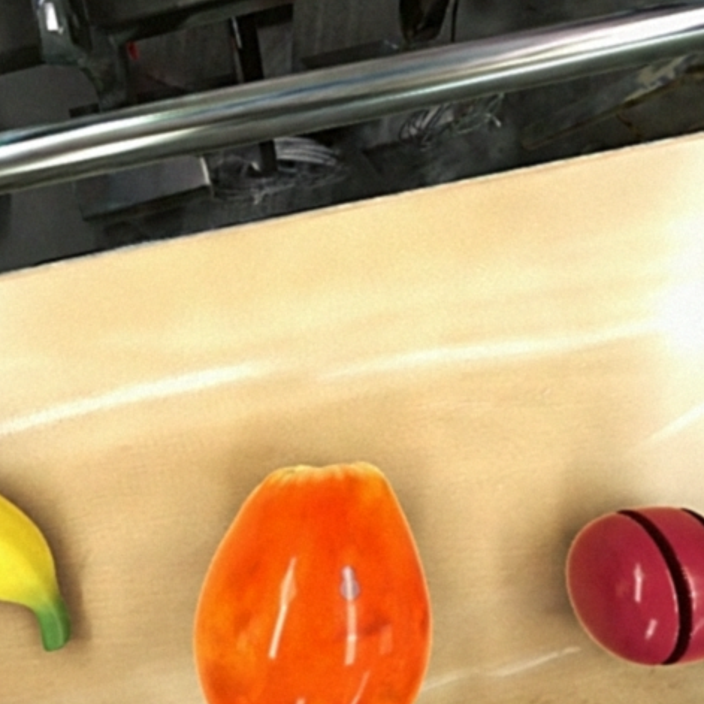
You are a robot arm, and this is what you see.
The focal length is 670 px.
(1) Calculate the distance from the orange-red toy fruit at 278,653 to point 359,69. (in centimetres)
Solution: 22.5
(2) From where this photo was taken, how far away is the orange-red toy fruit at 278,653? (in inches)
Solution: 7.4
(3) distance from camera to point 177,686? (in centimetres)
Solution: 25.9
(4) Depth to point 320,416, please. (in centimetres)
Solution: 26.2
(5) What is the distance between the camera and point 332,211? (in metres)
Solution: 0.261
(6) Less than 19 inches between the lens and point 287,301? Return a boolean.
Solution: true
